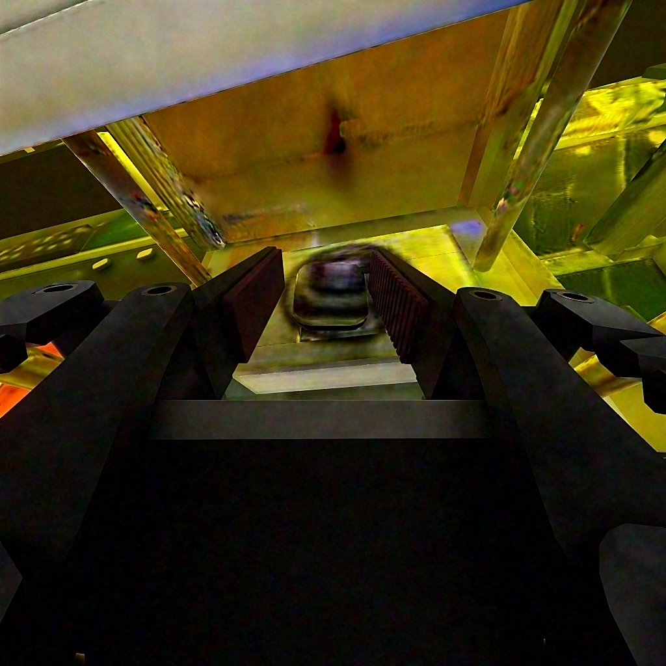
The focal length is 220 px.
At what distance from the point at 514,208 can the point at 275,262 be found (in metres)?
0.161

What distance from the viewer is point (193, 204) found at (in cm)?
22.3

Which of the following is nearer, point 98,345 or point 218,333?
point 98,345

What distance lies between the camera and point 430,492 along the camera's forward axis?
0.018 meters

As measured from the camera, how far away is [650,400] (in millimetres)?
26

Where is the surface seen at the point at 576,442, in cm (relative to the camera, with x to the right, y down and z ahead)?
(2.0, 0.9, 1.8)

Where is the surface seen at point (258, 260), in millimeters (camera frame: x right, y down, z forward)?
(-30, -29, 87)

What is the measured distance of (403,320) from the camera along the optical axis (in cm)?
6.7

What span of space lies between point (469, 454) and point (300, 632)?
18 mm

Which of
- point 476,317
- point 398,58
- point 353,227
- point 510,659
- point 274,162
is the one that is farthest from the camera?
point 353,227

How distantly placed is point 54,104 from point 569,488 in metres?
0.078

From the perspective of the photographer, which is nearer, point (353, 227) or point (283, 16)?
point (283, 16)

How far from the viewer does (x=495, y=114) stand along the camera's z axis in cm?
17.6

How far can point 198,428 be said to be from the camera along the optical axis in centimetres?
2.3

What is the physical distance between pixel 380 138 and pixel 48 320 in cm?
24.2

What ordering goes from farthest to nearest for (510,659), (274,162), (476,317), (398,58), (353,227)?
1. (353,227)
2. (274,162)
3. (398,58)
4. (476,317)
5. (510,659)

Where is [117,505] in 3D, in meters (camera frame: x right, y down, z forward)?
(-0.015, 0.012, 0.016)

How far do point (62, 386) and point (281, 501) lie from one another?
2.4 centimetres

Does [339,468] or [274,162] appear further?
[274,162]

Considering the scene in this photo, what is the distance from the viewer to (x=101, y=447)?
0.016 m

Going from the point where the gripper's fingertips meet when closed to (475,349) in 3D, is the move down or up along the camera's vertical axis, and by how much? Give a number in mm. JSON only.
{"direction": "down", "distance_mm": 38}

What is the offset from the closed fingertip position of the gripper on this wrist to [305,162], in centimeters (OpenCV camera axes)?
(-2.2, -12.0, 7.8)

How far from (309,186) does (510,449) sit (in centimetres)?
25.3

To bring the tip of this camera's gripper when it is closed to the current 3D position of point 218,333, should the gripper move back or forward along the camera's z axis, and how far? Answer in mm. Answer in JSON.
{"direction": "back", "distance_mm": 67}

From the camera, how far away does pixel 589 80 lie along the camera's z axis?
99 millimetres

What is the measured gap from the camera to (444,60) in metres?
0.155

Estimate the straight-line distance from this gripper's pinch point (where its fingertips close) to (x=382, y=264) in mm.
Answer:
38
